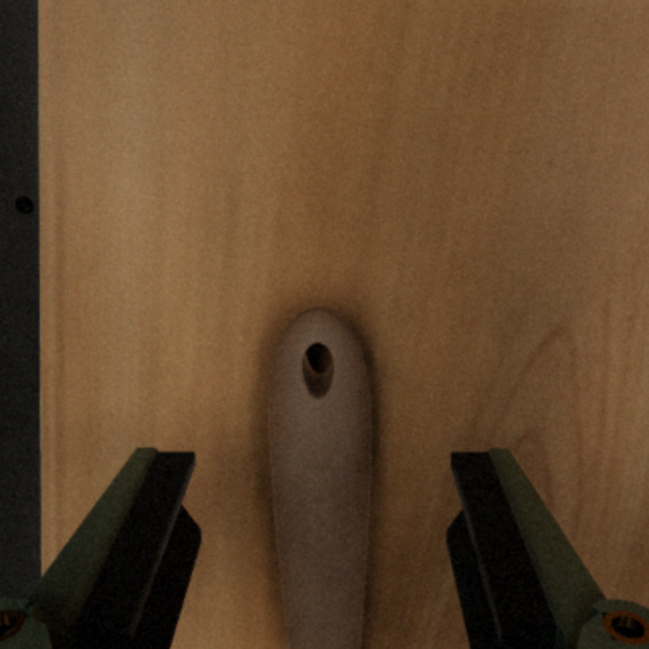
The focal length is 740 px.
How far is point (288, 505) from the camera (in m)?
0.176
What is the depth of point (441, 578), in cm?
20.3
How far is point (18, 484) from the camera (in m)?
0.464
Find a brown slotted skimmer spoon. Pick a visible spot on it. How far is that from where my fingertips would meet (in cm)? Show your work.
Where the fingertips would meet: at (323, 488), depth ≈ 15.5 cm
Brown slotted skimmer spoon: at (334, 576), depth ≈ 18.1 cm
Forward = object depth − fingertip depth = 18.1 − 15.5 = 2.6 cm
Right of the fingertips ≈ 0.2 cm
Down from the fingertips ≈ 2.7 cm
Straight-line distance = √(forward² + right² + down²) = √(2.6² + 0.2² + 2.7²) = 3.8 cm
